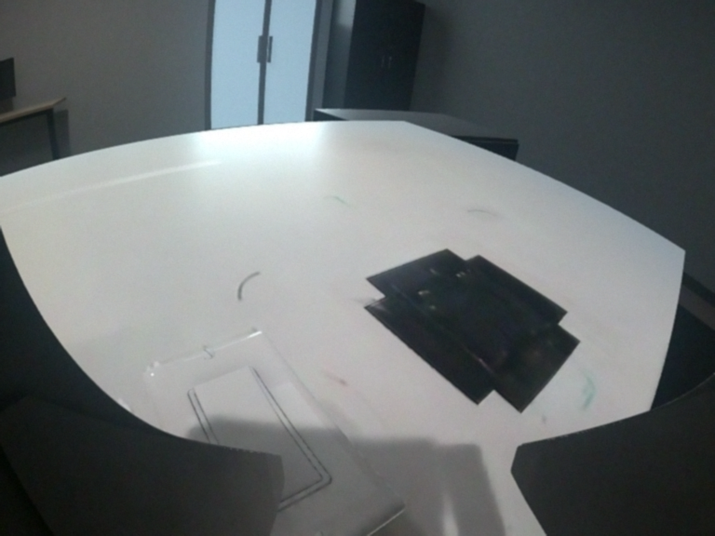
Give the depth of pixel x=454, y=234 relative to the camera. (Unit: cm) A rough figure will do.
The depth is 35 cm.
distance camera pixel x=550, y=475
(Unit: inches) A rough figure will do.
Around 3 in.
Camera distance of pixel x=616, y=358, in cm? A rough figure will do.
Maybe 22 cm.
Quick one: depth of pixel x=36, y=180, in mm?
It's roughly 390 mm from the lens.
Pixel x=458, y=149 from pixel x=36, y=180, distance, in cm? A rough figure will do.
I get 83 cm.
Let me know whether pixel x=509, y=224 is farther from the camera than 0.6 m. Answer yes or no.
no
